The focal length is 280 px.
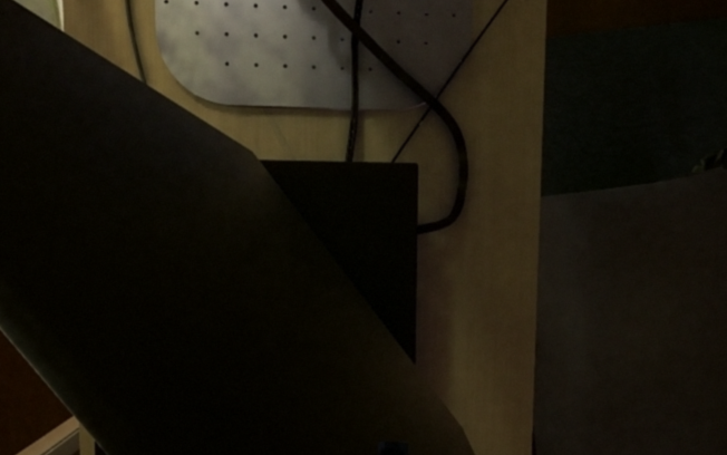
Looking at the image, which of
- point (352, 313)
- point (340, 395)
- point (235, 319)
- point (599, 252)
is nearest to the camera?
point (235, 319)

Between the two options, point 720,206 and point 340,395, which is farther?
point 720,206

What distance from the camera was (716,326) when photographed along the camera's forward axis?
87.1 cm

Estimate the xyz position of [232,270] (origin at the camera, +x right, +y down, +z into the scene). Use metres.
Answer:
(-0.044, 0.015, 0.093)

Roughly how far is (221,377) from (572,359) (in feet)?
3.80

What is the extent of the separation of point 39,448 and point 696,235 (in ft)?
7.38

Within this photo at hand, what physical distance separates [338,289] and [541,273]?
3.329 ft

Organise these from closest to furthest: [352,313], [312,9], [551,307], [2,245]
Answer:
[2,245]
[352,313]
[312,9]
[551,307]

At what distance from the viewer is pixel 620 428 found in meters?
0.85

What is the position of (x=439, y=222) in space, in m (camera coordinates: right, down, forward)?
(0.103, -0.004, 0.372)

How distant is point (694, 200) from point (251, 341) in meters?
1.34

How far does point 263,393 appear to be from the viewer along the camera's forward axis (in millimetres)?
67

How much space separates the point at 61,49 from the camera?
9.5 cm

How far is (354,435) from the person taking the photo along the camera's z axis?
88 mm

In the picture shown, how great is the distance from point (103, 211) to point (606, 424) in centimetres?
132.3

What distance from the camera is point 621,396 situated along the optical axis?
85.1cm

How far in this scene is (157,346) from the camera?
2.04 inches

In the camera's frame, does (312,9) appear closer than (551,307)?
Yes

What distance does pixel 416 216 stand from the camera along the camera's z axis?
0.31 m

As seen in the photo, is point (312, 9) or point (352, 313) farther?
point (312, 9)

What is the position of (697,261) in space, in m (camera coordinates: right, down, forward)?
(1.067, 0.114, 0.864)

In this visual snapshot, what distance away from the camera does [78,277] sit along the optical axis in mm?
48

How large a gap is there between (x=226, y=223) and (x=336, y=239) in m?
0.20
